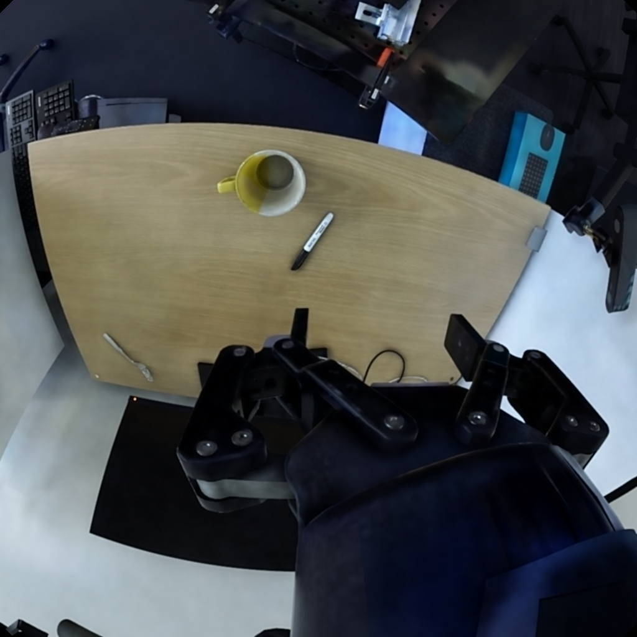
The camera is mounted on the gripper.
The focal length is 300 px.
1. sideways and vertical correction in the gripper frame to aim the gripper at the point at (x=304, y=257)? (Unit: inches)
left 2.8 inches, then down 2.7 inches
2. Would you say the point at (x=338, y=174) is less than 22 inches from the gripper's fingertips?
yep
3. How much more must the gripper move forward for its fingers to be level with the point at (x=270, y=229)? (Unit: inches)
about 16.1 inches
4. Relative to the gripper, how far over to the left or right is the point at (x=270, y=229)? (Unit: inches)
left 5.2 inches
